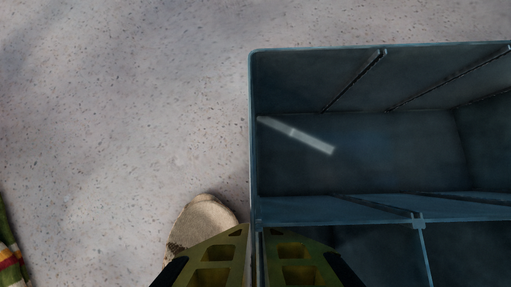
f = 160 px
### Could you estimate how far the green striped sock at column 4, row 225 is from the fingertips of the gripper (inches)?
Right now, the green striped sock at column 4, row 225 is 11.8 in from the gripper tips.

